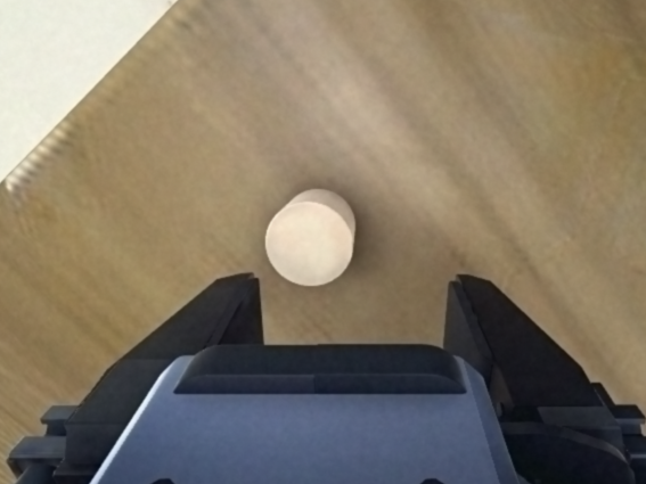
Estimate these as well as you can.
The gripper's remaining advance to be level with the short light wooden cylinder @ (309, 248) is 3 cm.
Lining my fingers up with pixel (39, 385) takes a sideways move of 15 cm left.
In the pointing direction, the distance still to close between the jaws and pixel (425, 158) is 7 cm.
The short light wooden cylinder @ (309, 248) lies to the gripper's left.
